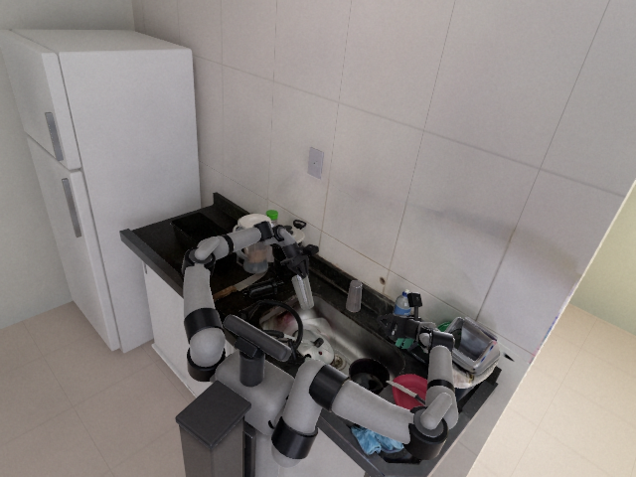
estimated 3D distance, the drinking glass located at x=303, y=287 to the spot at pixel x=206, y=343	1.8 ft
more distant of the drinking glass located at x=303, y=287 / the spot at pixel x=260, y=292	the spot at pixel x=260, y=292
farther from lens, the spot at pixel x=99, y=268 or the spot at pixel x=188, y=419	the spot at pixel x=99, y=268
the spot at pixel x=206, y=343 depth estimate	3.1 ft
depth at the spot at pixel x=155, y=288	7.0 ft
